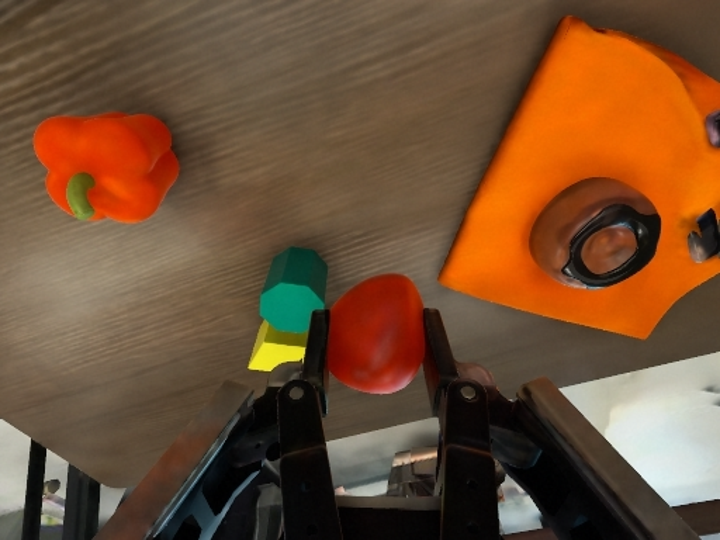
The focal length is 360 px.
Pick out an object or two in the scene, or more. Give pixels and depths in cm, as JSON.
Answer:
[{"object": "bell pepper", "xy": [116, 145], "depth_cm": 14.6}, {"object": "red toy fruit", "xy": [380, 303], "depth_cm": 13.3}, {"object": "green block", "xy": [290, 304], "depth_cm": 21.0}]

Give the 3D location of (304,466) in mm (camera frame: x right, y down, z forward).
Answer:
(-13, 47, 88)

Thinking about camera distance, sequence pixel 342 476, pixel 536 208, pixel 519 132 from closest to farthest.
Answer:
1. pixel 519 132
2. pixel 536 208
3. pixel 342 476

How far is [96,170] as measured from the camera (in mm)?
149

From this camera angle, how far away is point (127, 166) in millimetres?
150

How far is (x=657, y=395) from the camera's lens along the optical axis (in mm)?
1466

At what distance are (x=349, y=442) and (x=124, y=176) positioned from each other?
166.1 centimetres

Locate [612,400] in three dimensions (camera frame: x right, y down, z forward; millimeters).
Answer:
(1025, 528, 1476)

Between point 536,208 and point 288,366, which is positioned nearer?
point 288,366

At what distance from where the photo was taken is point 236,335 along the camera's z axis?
27.8 cm

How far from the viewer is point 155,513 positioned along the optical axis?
0.262 feet

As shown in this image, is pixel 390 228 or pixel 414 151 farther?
pixel 390 228

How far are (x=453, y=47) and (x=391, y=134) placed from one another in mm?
49

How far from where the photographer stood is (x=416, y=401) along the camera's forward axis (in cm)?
32.7

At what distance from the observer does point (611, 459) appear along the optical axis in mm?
90

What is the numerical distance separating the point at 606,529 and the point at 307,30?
210mm

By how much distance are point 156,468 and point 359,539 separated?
5.1 cm

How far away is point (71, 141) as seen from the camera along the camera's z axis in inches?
5.64
